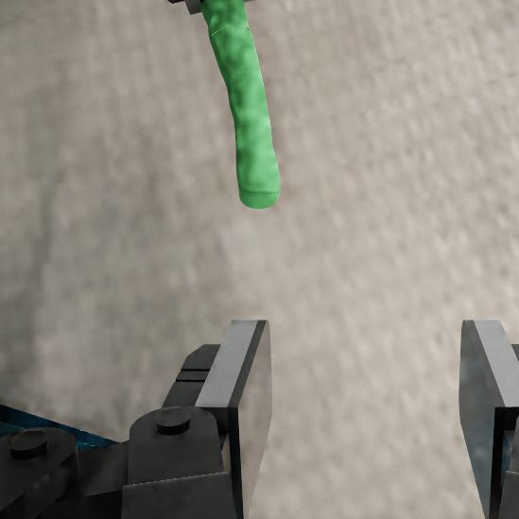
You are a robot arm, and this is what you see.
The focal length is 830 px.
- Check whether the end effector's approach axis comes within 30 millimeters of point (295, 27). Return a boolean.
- False
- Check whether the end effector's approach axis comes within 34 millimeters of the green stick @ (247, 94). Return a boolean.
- False
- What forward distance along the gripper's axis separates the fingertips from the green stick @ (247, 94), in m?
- 0.136 meters.
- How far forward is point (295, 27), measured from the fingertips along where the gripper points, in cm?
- 18.9 centimeters.
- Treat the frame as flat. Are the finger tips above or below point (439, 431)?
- Above.
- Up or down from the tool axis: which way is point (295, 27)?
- Up.
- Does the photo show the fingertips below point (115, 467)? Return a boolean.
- False.
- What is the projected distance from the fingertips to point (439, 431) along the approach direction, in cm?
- 10.1 centimeters.
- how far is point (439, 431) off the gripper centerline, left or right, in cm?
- 2.5 centimeters to the right.
